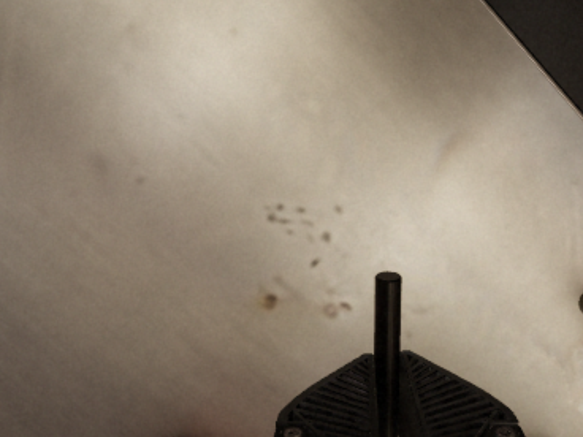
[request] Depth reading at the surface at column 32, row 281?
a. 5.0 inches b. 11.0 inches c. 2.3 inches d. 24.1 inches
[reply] b
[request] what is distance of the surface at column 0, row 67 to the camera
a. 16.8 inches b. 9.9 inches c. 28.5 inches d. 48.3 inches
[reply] b
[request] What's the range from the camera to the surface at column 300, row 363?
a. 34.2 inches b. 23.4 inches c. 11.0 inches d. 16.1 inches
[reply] c
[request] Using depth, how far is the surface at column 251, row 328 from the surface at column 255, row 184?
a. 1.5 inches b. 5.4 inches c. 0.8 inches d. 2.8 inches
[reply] d
